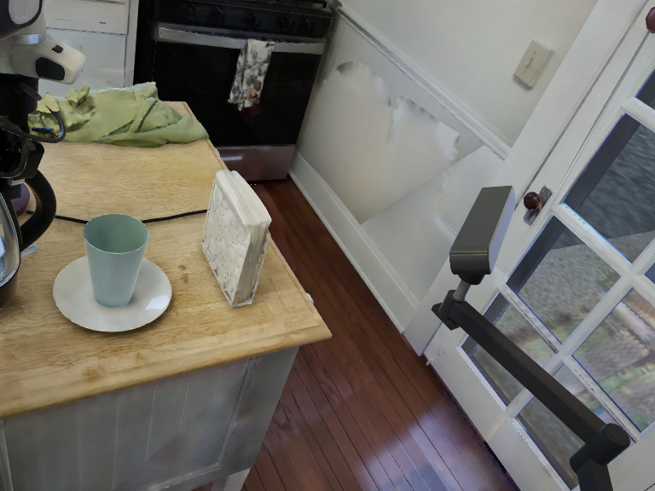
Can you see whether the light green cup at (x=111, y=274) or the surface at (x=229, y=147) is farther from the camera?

The surface at (x=229, y=147) is more distant.

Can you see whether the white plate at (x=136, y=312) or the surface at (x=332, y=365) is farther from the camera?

The surface at (x=332, y=365) is more distant.

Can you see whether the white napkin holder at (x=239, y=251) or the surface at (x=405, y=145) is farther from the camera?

The surface at (x=405, y=145) is more distant.

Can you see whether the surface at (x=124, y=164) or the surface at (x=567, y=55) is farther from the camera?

The surface at (x=567, y=55) is more distant.

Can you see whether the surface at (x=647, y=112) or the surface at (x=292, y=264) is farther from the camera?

The surface at (x=292, y=264) is more distant.

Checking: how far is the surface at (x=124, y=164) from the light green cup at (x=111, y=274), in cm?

Estimated: 42 cm.

